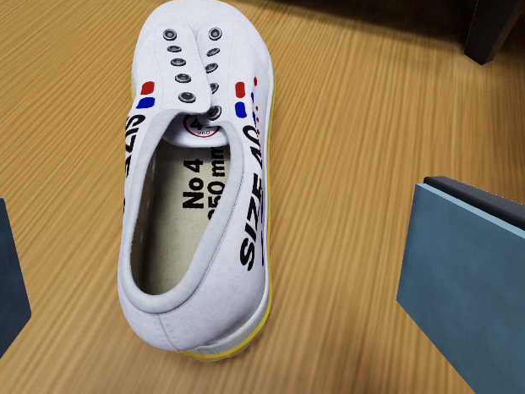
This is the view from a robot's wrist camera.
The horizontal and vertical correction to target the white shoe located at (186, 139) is 0.012 metres left and 0.006 metres up.
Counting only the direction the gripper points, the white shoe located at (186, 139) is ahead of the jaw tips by 0.106 metres.
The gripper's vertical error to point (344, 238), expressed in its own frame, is 0.046 metres down.
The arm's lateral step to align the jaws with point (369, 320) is 0.074 metres right.
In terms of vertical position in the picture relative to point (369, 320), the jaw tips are further up.
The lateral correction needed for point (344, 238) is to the right.
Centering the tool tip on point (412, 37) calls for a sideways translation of 0.171 metres right.
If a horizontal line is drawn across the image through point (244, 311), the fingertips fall above it.
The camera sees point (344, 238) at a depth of 0.181 metres.
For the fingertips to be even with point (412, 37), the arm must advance 0.237 metres.
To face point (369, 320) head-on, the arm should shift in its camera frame down.
